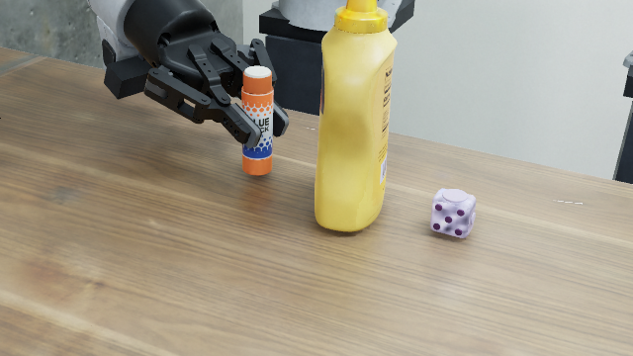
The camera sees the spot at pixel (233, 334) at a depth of 19 inches.
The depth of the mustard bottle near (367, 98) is 22 inches.
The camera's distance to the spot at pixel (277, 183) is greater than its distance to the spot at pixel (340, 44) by 5 inches.
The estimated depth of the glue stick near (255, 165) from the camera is 26 inches.
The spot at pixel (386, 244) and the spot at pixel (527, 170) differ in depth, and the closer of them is the spot at pixel (386, 244).
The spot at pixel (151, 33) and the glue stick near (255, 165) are 6 inches apart.
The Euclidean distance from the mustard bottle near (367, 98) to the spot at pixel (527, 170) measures 9 inches.
